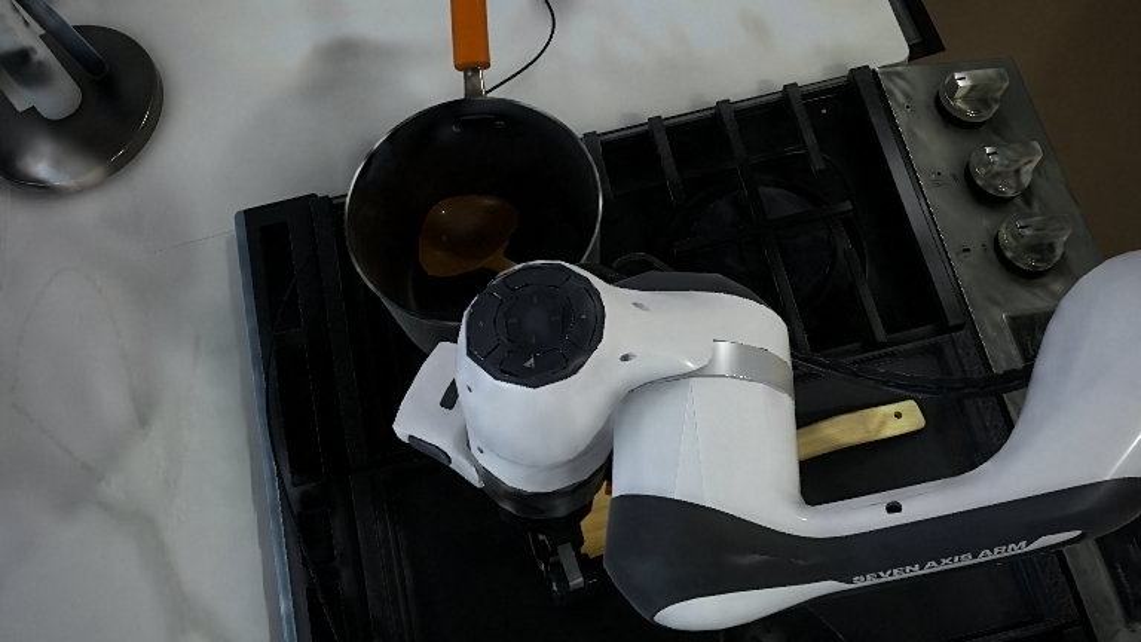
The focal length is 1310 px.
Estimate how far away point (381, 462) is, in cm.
103.3
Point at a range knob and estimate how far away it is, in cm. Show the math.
Location: (964, 88)
Edges: (938, 95), (999, 95)
Size in pixels = 999 - 938 = 61 px
Actual size ~ 5.2 cm
Depth = focal length * actual size / size in pixels = 1310 * 5.2 / 61 = 111.7 cm
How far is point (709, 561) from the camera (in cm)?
61.4
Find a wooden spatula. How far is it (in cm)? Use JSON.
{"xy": [852, 424], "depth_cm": 97.4}
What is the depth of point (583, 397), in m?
0.64
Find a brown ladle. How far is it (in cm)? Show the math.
Location: (483, 241)
Edges: (420, 236), (513, 236)
Size in pixels = 513 - 420 = 93 px
Actual size ~ 7.8 cm
Depth = focal length * actual size / size in pixels = 1310 * 7.8 / 93 = 109.9 cm
